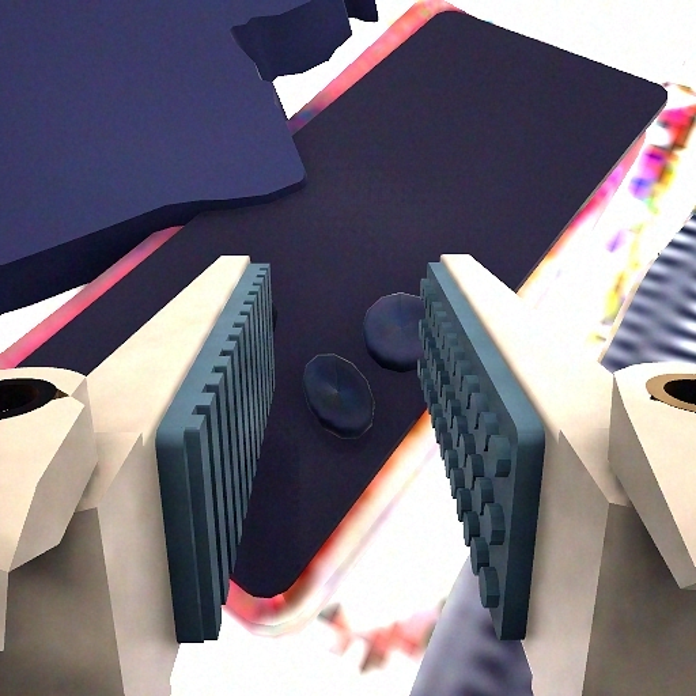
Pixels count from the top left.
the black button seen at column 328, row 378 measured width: 1 cm.
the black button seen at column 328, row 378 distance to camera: 12 cm.
